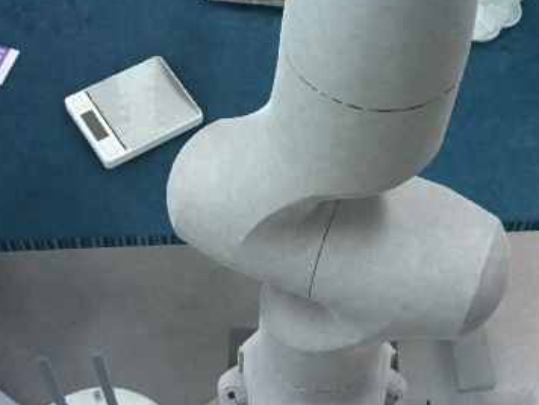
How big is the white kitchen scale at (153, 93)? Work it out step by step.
Actual span ≈ 12.4 cm
Edges: (85, 135), (182, 86)
Span in the image = √((182 - 85)² + (135 - 86)²) = 109 px
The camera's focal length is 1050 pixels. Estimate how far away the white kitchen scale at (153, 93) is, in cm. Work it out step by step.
Depth = focal length × actual span / span in the image = 1050 × 12.4 / 109 = 119.4 cm
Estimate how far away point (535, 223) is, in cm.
120.3
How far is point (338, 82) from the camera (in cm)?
56.8
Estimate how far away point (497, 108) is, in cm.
127.6
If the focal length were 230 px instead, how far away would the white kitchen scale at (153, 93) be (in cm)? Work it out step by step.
Depth = focal length × actual span / span in the image = 230 × 12.4 / 109 = 26.2 cm
